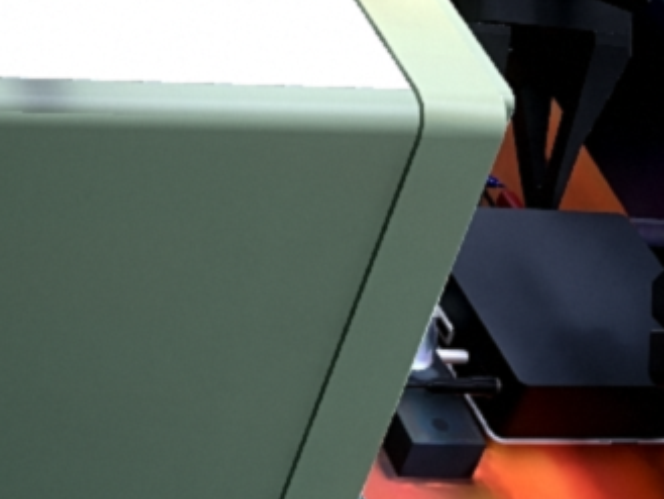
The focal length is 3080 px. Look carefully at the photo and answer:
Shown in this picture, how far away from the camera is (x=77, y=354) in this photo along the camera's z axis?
2.053 feet

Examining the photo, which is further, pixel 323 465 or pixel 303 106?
pixel 323 465

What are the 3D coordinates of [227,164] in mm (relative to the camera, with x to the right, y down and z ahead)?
(-21, -17, 608)

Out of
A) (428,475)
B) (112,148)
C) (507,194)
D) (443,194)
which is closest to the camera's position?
(112,148)

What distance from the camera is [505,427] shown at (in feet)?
3.680

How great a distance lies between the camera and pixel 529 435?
1129mm

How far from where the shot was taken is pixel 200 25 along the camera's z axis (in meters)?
0.619

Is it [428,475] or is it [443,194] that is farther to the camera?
[428,475]

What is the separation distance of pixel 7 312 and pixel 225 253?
1.80 inches

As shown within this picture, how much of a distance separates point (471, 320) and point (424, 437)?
0.066m

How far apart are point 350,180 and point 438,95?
0.025 m

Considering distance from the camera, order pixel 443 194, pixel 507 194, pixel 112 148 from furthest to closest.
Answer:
pixel 507 194 → pixel 443 194 → pixel 112 148

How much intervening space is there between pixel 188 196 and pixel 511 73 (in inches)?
26.11

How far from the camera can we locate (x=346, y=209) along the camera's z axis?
0.628 metres

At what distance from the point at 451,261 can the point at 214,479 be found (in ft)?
0.233

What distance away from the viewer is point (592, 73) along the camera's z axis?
3.984ft

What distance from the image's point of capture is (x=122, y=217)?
1.989 feet

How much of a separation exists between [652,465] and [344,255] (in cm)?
53.6

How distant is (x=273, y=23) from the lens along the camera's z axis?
24.73 inches

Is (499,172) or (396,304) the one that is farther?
(499,172)

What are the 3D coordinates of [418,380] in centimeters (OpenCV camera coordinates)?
(3.2, 4.8, 111.7)

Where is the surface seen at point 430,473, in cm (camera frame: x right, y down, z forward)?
(3.5, 8.0, 110.0)

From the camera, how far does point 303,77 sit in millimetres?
615
